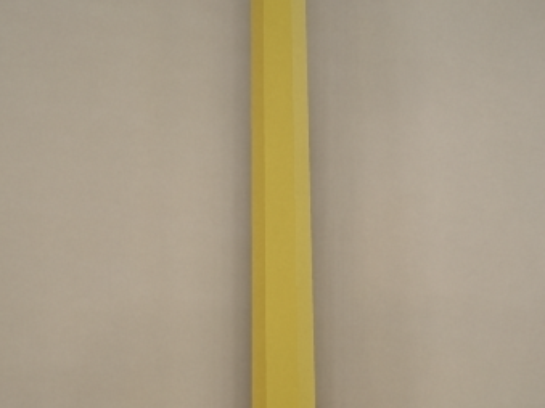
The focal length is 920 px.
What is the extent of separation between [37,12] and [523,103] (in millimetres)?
79

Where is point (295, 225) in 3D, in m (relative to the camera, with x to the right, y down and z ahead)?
(0.003, 0.003, 0.118)

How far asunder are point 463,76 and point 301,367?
0.06 meters

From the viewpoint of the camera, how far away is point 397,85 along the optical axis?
0.14m

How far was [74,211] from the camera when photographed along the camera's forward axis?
139mm

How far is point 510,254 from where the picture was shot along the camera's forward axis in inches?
5.27

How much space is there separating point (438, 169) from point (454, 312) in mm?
23

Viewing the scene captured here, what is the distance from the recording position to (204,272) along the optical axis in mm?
135

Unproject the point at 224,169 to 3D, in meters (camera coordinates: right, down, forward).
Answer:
(-0.007, -0.005, 0.141)

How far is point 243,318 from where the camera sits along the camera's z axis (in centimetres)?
13.2

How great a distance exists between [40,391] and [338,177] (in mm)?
53

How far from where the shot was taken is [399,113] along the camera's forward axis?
0.471ft

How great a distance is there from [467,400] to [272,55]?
55mm

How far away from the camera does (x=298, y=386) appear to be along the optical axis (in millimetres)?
110

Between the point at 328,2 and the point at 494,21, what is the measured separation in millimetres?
27

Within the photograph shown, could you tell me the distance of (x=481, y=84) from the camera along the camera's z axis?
145mm

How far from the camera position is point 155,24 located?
0.15m

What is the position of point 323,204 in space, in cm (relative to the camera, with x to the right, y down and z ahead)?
(0.8, 0.0, 13.8)
